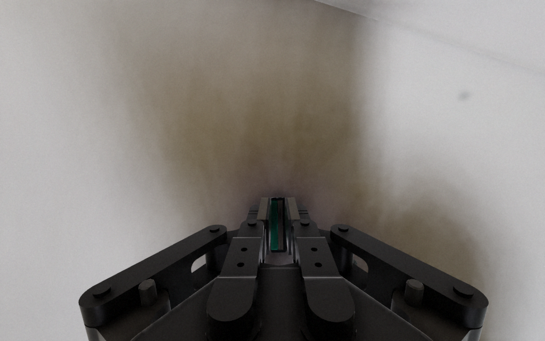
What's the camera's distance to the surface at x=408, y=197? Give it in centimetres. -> 17.9 cm
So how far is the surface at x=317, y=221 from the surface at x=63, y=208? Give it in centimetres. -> 20.8 cm
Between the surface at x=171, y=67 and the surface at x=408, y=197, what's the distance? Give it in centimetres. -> 22.6 cm
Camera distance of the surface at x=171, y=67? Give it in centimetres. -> 19.7 cm
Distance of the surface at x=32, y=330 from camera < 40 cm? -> Yes
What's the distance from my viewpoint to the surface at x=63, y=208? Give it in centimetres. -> 18.6 cm
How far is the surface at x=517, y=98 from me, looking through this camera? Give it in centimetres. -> 18.5 cm
